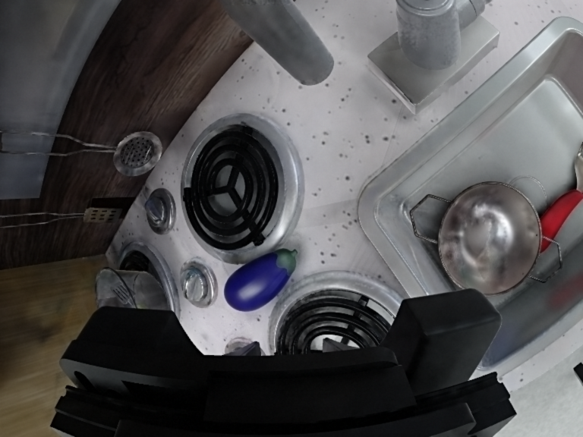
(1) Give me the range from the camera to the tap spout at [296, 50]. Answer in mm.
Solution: 73
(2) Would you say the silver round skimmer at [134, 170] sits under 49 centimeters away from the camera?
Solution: Yes
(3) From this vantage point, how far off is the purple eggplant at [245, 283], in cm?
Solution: 20.4
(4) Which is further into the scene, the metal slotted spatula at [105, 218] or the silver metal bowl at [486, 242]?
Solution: metal slotted spatula
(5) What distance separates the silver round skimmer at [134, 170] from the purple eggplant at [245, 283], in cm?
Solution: 17.2
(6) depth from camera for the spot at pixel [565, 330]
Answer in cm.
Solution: 12.3
